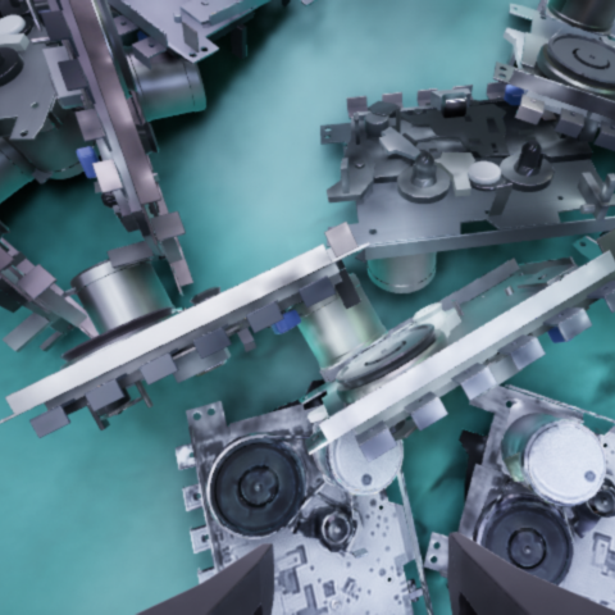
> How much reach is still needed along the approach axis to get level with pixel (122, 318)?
~7.5 centimeters
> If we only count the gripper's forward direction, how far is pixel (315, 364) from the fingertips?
~11.1 centimeters
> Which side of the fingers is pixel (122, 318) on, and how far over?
left by 9.2 centimeters
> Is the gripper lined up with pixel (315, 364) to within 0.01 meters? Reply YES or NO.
NO
